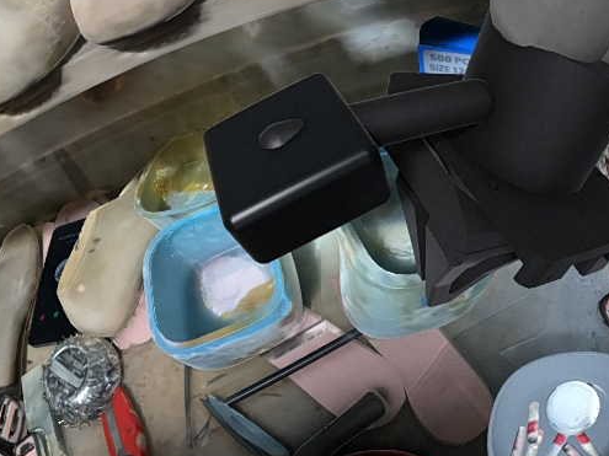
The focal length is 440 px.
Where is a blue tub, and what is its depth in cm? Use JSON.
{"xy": [190, 279], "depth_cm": 37.3}
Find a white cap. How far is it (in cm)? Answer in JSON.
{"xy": [562, 416], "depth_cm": 25.5}
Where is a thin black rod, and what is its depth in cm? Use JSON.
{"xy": [316, 355], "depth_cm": 31.5}
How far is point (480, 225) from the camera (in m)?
0.144
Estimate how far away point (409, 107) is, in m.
0.115
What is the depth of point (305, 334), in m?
0.335
